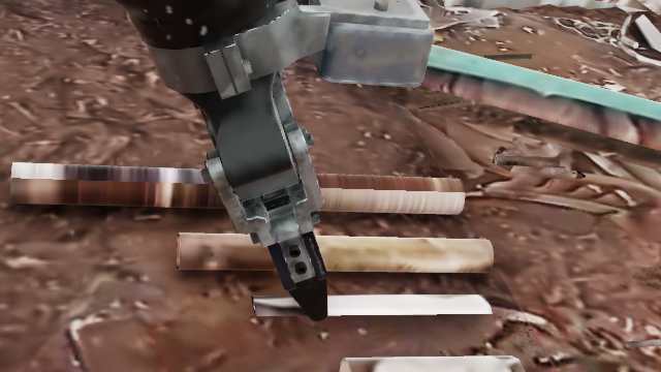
> Does the gap between the lens and the slim cream rod at x=347, y=253 exceed 0.85 meters?
No.
> How much farther into the scene does the long thin green pipe at x=512, y=81 lie than the long narrow strip at x=391, y=308?
0.196 meters, approximately.
> What's the z-distance of the reddish-brown rod at x=43, y=181 from the camera?
Estimated at 0.471 meters.
> Give me the range from the camera to the surface at x=355, y=219.
Depth: 0.522 meters.
